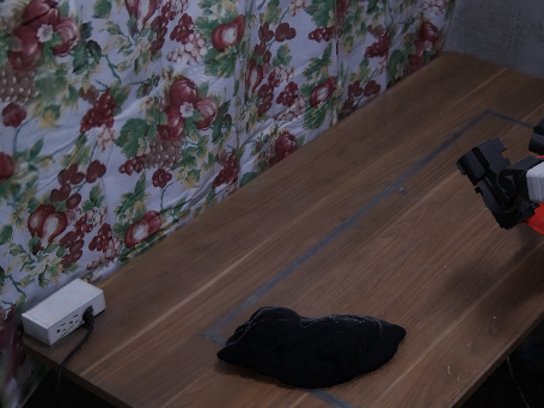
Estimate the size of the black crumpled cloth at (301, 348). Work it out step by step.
True span ~ 29.6 cm
Edge pixels: (227, 340), (392, 358)
Span in the image = sqrt((392 - 227)**2 + (358 - 340)**2) = 166 px
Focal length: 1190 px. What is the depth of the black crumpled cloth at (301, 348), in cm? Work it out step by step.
Depth = focal length * true span / span in the image = 1190 * 29.6 / 166 = 212.2 cm
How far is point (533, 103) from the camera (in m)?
2.940
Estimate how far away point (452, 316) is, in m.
2.261
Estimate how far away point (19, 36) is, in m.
1.950
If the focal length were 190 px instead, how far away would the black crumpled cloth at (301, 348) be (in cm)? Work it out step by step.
Depth = focal length * true span / span in the image = 190 * 29.6 / 166 = 33.9 cm
